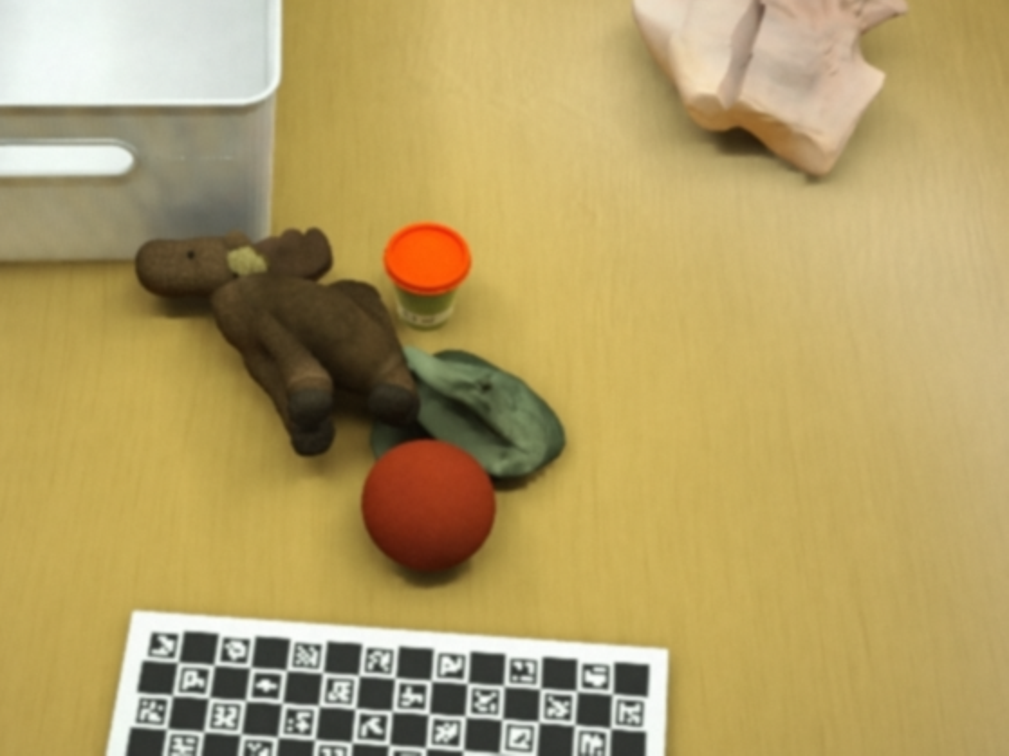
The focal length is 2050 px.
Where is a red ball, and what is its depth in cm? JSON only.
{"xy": [443, 491], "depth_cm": 119.1}
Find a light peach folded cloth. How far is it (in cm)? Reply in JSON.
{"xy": [710, 33], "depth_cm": 142.0}
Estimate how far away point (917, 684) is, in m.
1.198
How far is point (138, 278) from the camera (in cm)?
131.8
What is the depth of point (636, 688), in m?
1.183
